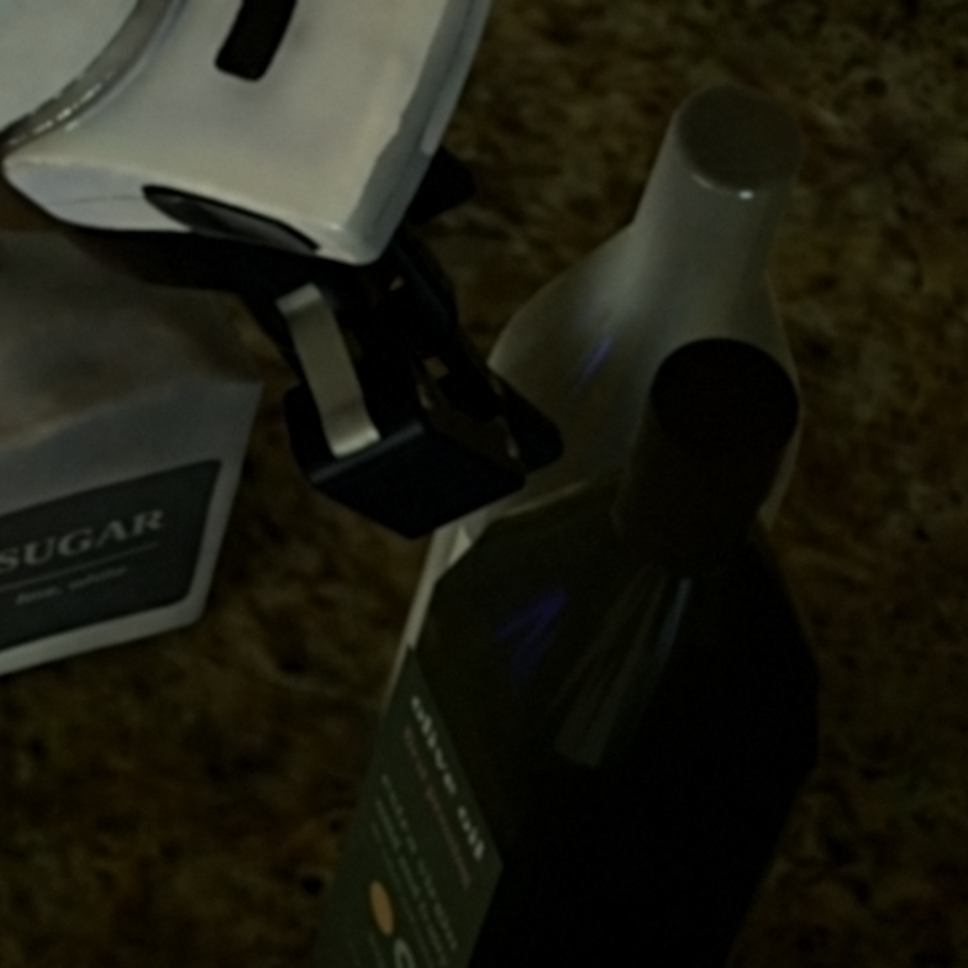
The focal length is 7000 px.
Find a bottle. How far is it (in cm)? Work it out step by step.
Pixel: (747, 415)
Opposite edges: (679, 520), (748, 343)
Size in pixels = √((748 − 679)² + (520 − 343)²) = 190 px
True size ≈ 4.0 cm
Depth = focal length × true size / size in pixels = 7000 × 4.0 / 190 = 147.4 cm
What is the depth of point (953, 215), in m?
1.888
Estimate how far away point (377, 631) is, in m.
1.788
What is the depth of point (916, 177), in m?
1.893
